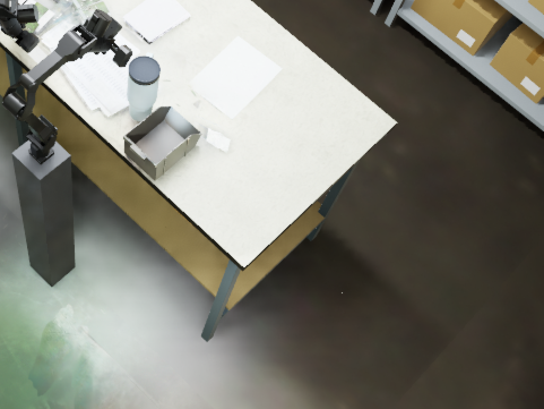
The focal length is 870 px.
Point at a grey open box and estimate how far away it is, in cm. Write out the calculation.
Position in the image: (165, 124)
Edges: (136, 164), (183, 117)
Size in pixels = sqrt((183 - 136)^2 + (164 - 117)^2) = 66 px
Physical size ≈ 23.5 cm
Depth = focal length * physical size / size in pixels = 870 * 23.5 / 66 = 309.8 cm
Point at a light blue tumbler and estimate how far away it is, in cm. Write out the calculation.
Position in the image: (141, 96)
Edges: (126, 95), (155, 98)
Size in pixels = sqrt((155 - 126)^2 + (98 - 95)^2) = 29 px
Physical size ≈ 9.7 cm
Depth = focal length * physical size / size in pixels = 870 * 9.7 / 29 = 291.0 cm
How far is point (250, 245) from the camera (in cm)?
288.3
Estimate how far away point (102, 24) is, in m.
2.58
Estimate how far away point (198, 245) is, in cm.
367.1
